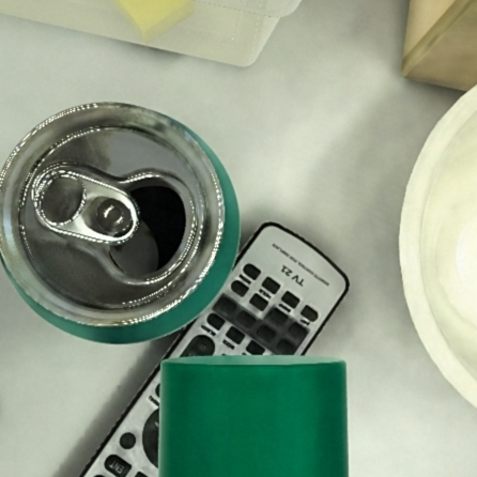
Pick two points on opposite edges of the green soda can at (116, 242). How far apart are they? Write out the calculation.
Real size ≈ 6.0 cm
Opposite edges: (116, 102), (116, 344)
Apparent size = 344 - 102 = 242 px
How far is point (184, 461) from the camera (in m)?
0.07
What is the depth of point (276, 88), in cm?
26.1
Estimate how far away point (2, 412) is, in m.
0.23
